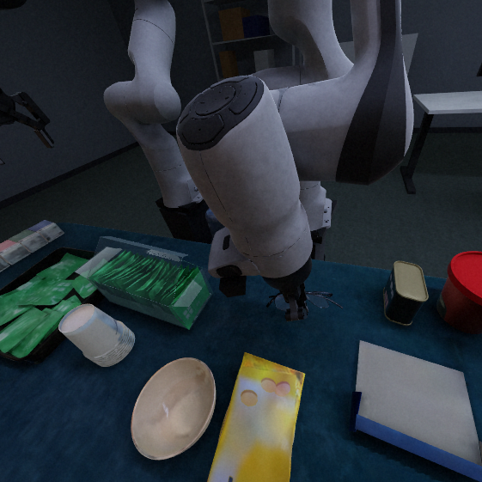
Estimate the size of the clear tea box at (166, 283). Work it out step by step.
True span ~ 27.3 cm
Opposite edges: (91, 257), (209, 299)
Span in the image = sqrt((209 - 91)**2 + (299 - 257)**2) = 125 px
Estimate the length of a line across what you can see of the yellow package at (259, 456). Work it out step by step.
True span ~ 9.4 cm
Opposite edges: (214, 452), (291, 459)
Span in the image = sqrt((291 - 214)**2 + (459 - 452)**2) = 77 px
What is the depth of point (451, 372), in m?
0.352
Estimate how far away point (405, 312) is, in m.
0.398
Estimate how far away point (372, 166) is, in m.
0.185
